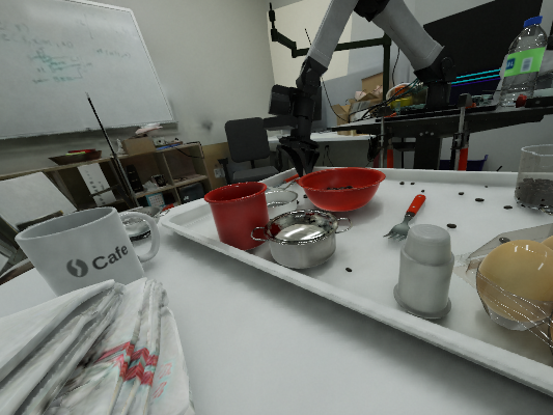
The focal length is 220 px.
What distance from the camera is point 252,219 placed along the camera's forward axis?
30.3cm

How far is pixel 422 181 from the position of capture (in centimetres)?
46.3

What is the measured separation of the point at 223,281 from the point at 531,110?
2.307 feet

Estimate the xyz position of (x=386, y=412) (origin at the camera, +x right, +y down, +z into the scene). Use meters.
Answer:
(0.068, 0.125, 0.125)

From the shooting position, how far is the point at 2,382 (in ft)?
0.363

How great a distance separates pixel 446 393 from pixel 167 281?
0.297 metres

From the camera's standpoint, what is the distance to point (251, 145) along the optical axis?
7.781 feet

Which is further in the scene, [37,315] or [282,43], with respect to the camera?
[282,43]

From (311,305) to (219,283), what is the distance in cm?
11.9

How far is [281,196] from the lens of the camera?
0.479 m

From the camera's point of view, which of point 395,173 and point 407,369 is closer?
point 407,369

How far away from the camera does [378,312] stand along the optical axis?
15.4cm

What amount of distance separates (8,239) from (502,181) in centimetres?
190.0

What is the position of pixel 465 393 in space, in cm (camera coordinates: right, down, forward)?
(11.9, 11.7, 12.3)

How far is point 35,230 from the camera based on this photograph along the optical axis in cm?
26.8

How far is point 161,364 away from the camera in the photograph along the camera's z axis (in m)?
0.156

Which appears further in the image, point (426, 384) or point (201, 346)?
point (201, 346)
